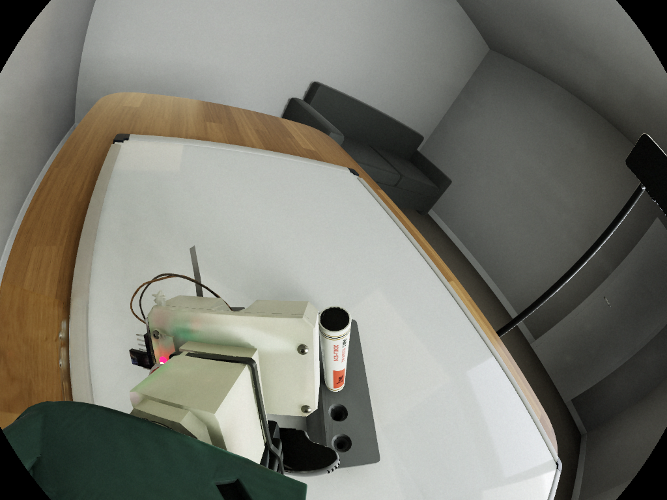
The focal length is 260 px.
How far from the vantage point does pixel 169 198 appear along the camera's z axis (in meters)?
0.294

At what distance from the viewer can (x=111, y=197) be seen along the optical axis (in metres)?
0.240

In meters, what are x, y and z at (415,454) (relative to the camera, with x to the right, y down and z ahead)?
(0.086, 0.214, 0.205)

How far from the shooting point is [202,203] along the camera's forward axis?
12.64 inches

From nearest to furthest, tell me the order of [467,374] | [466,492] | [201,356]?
1. [201,356]
2. [466,492]
3. [467,374]

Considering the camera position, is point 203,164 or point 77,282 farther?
point 203,164

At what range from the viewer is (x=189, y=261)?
0.250m

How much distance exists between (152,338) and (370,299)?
0.293 m

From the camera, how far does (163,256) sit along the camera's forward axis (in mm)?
235

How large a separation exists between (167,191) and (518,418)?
2.182 feet

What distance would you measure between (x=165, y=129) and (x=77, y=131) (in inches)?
7.66

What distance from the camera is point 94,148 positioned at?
0.279 metres

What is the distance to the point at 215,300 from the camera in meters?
0.107

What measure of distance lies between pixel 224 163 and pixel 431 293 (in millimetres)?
436

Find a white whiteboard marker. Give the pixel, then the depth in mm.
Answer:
[338, 336], 128 mm

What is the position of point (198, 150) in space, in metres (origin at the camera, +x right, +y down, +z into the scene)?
(-0.245, -0.181, 0.407)

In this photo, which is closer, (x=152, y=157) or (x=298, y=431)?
(x=298, y=431)

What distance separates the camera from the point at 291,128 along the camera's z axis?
750mm
